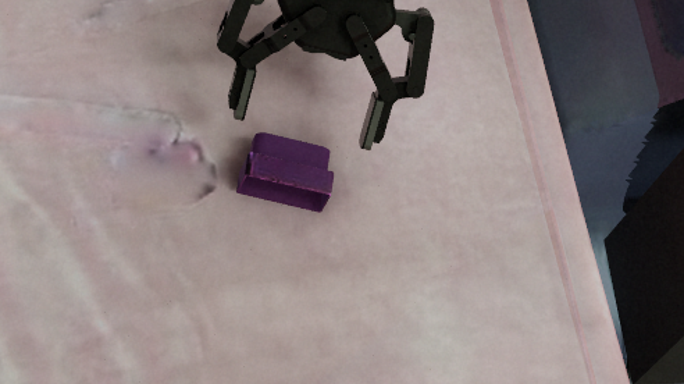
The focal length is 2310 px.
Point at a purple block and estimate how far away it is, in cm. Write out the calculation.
Position in the image: (288, 182)
Endpoints: (244, 161), (333, 182)
Apparent span = √((333 − 244)² + (182 − 161)²) = 91 px
Physical span ≈ 6.5 cm
Distance from the camera = focal length × physical span ÷ apparent span = 2310 × 6.5 ÷ 91 = 165.0 cm
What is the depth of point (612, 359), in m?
1.670
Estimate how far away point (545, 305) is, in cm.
166.4
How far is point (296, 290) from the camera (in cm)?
162.4
